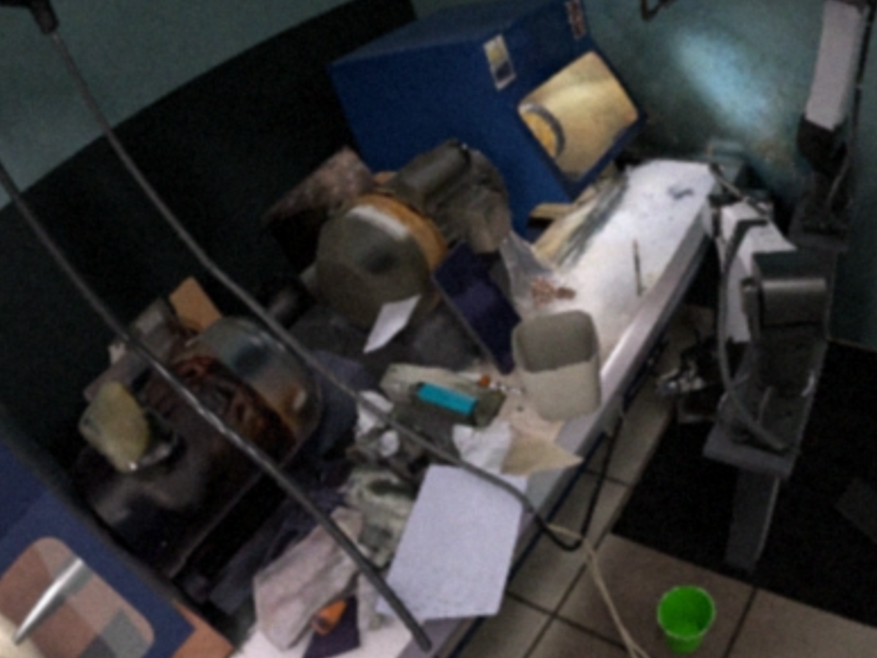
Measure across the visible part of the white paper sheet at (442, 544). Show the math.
Physical span ≈ 11.2 cm
Edge pixels: (405, 532), (508, 567)
Span in the image = sqrt((508 - 405)^2 + (567 - 532)^2) = 109 px
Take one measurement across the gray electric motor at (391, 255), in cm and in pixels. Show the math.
Physical span ≈ 28.7 cm
Edge pixels: (330, 301), (499, 174)
Span in the image = sqrt((499 - 330)^2 + (301 - 174)^2) = 211 px
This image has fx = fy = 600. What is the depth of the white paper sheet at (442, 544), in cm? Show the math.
Depth = focal length * physical span / span in the image = 600 * 11.2 / 109 = 61.7 cm
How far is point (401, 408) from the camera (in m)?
0.730
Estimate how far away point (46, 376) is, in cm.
81.4
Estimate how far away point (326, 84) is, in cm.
109.1
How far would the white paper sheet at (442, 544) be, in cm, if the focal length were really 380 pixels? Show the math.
Depth = focal length * physical span / span in the image = 380 * 11.2 / 109 = 39.0 cm
